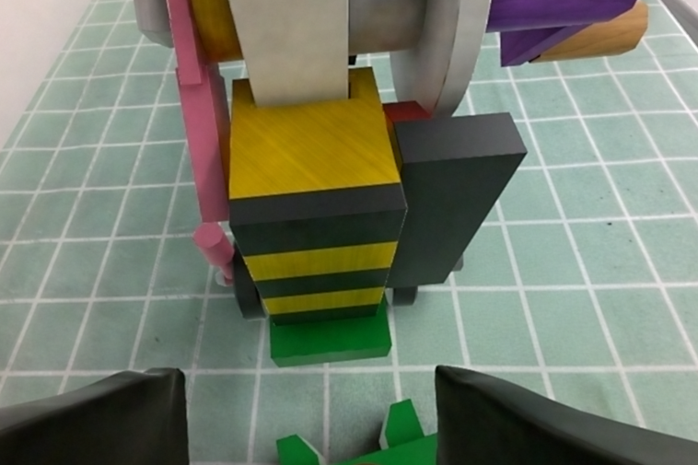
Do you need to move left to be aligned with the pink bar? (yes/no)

yes

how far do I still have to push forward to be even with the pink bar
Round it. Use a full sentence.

Measured along the approach axis, the fingertips are short of the pink bar by 1cm.

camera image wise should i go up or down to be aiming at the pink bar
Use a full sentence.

To aim directly at the pink bar, the end effector must shift, in its own camera frame, up.

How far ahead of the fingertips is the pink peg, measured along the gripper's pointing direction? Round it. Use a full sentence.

Looking down the gripper's axis, the fingertips are behind the pink peg by 11cm.

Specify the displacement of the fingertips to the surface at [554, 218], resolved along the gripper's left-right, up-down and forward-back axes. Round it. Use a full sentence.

In the tool frame, the surface at [554, 218] is offset from the fingertips by 16cm to the right, 4cm up and 18cm forward.

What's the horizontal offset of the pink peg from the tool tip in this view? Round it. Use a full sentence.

Lining my fingers up with the pink peg takes a sideways move of 5cm to the left.

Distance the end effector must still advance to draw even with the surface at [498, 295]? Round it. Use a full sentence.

The approach-axis offset between the TCP and the surface at [498, 295] is 15cm.

